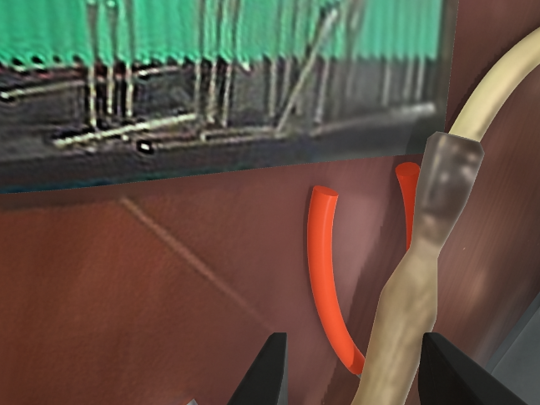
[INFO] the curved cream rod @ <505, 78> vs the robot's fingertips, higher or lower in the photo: higher
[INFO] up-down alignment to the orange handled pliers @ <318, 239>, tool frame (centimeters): down: 1.3
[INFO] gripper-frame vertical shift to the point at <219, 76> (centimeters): up: 4.4
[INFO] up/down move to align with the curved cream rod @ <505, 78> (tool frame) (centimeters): up: 3.7
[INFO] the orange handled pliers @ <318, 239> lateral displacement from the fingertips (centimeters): left: 0.5
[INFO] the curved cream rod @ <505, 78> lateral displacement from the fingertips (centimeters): right: 6.5
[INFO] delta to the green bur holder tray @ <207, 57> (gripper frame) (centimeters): left: 3.7, up: 5.0, forward: 6.2
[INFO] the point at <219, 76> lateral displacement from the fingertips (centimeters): left: 3.4
